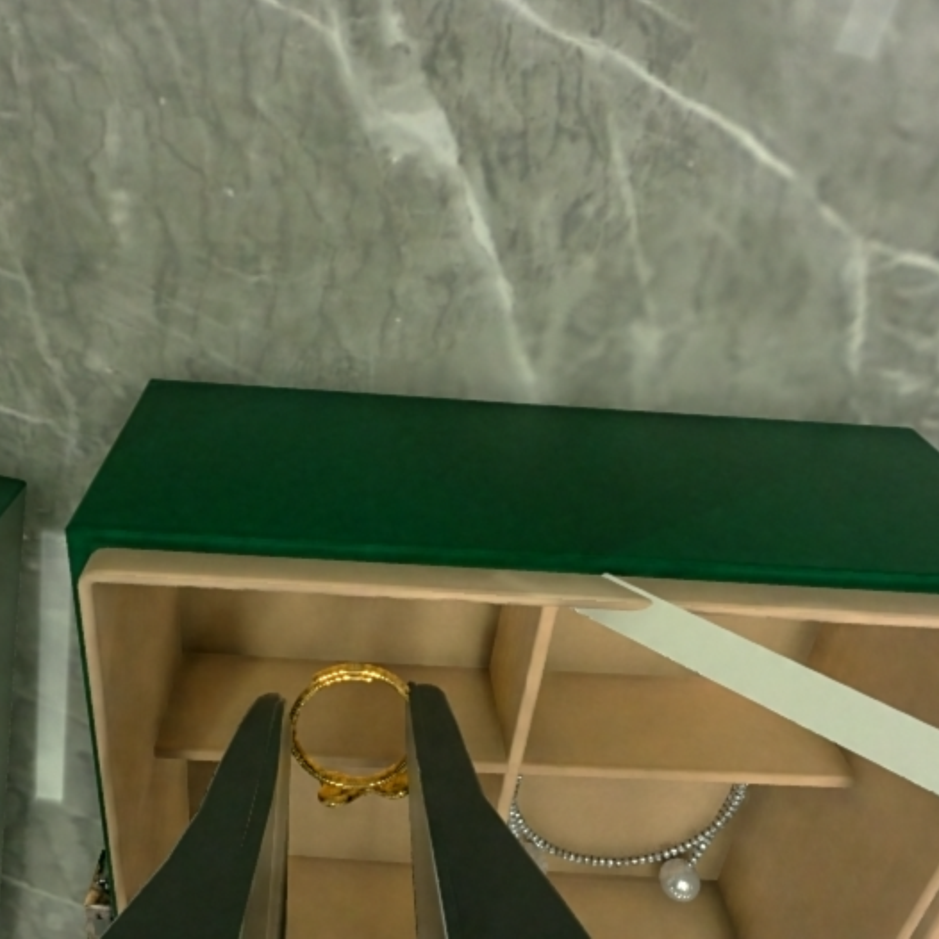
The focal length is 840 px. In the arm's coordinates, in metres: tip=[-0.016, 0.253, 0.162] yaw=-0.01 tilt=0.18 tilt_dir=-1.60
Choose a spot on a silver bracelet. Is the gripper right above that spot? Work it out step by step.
Silver bracelet: at (677, 879)
Where the gripper would land: (361, 521)
Error right in the image: about 0.090 m
Error up in the image: about -0.116 m
Image right, in the arm's axes = (cos(yaw), sin(yaw)) = (cos(-0.01), sin(-0.01)) = (1.000, -0.010)
Image up, in the arm's axes = (-sin(yaw), cos(yaw)) = (0.010, 1.000)
Move = error right * image right + error up * image up = 0.090 * (1.000, -0.010) + (-0.116) * (0.010, 1.000) = (0.089, -0.117) m
Goal = tip + move = (-0.016, 0.253) + (0.089, -0.117) = (0.073, 0.136) m
Distance to move = sqrt(0.089^2 + (-0.117)^2) = 0.147 m
Lined up (within 0.02 m)? 0.147 >= 0.02, so no
